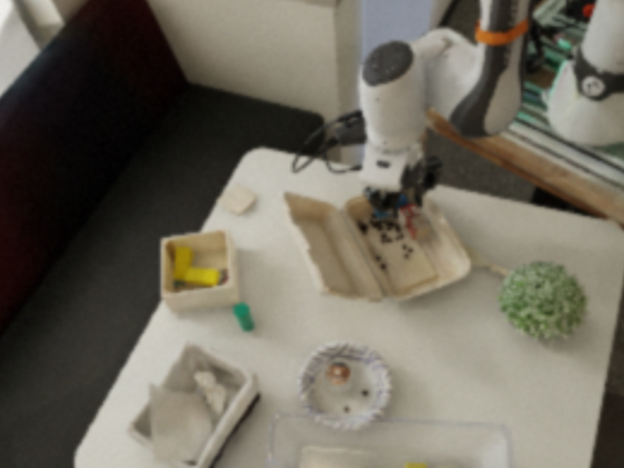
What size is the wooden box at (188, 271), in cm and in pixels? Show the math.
True size ≈ 14.7 cm
Opposite edges: (161, 276), (237, 264)
Size in the image = sqrt((237 - 161)^2 + (276 - 264)^2) = 77 px
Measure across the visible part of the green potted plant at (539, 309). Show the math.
True size ≈ 11.5 cm
Opposite edges: (531, 335), (555, 264)
Size in the image = sqrt((555 - 531)^2 + (335 - 264)^2) = 75 px
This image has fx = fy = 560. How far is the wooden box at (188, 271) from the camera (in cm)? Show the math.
Distance from the camera = focal length * true size / size in the image = 560 * 14.7 / 77 = 106.9 cm
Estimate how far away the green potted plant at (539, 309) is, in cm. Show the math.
Distance from the camera = focal length * true size / size in the image = 560 * 11.5 / 75 = 85.9 cm
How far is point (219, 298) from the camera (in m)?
1.036
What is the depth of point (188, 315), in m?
1.062
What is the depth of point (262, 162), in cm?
122.0
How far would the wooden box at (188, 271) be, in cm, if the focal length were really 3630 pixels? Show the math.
Distance from the camera = focal length * true size / size in the image = 3630 * 14.7 / 77 = 693.0 cm
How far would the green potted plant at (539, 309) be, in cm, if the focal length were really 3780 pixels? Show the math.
Distance from the camera = focal length * true size / size in the image = 3780 * 11.5 / 75 = 579.6 cm
